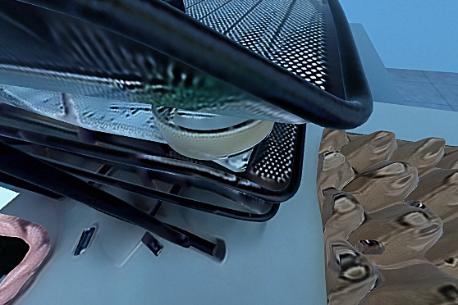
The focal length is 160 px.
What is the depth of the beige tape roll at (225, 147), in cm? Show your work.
Physical size ≈ 6.2 cm
Opposite edges: (159, 129), (260, 143)
Size in the image = √((260 - 159)² + (143 - 129)²) = 102 px
Distance = focal length × physical size / size in the image = 160 × 6.2 / 102 = 9.7 cm
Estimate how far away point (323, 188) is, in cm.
18.3
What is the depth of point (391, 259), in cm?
15.1
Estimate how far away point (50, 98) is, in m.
0.162
